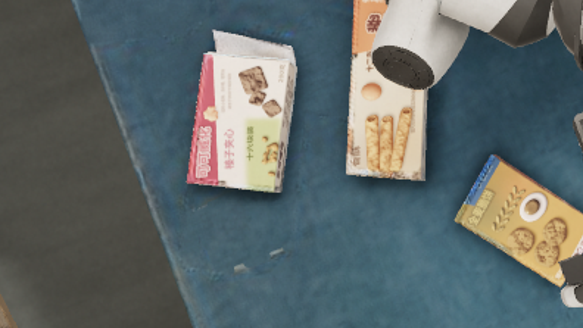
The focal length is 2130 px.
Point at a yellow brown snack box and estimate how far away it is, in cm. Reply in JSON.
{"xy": [527, 239], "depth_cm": 246.8}
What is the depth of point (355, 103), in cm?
245.8
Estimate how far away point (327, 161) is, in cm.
249.9
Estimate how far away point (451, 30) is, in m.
2.190
